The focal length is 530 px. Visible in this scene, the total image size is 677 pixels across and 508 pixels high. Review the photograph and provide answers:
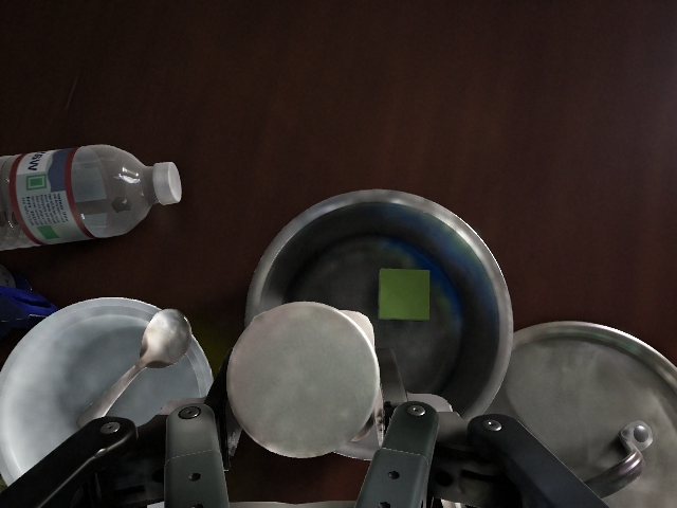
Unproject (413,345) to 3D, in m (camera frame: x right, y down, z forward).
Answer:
(0.053, 0.065, 0.378)

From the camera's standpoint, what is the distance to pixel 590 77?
0.419 meters

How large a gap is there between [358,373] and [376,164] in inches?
11.11

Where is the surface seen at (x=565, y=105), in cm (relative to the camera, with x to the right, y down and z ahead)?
(17.7, -11.6, 41.5)

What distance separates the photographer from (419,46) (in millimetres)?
425

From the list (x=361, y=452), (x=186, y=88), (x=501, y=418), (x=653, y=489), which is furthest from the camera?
(x=186, y=88)

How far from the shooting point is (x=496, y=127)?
41.2cm

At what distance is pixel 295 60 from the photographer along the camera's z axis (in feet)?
1.387

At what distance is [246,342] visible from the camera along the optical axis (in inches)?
5.74

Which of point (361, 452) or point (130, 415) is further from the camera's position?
point (130, 415)

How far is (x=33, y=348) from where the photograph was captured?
32.7cm

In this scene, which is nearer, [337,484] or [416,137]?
[337,484]

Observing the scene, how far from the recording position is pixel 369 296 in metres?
0.385

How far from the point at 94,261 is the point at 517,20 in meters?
0.380

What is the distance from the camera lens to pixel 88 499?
0.136 meters

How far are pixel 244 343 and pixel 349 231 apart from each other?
0.231 meters

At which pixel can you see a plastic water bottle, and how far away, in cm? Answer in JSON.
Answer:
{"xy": [50, 183], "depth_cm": 34.0}
